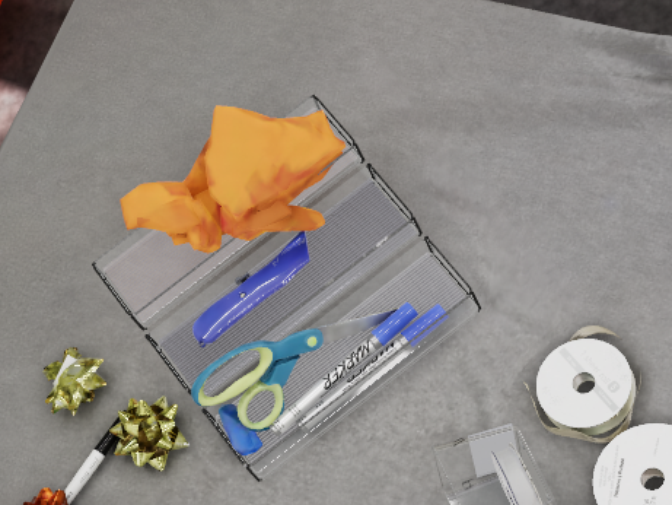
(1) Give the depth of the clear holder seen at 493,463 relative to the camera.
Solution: 1.88 m or so.
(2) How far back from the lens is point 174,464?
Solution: Around 2.06 m.
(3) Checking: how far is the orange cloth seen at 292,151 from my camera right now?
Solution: That's 2.02 m.
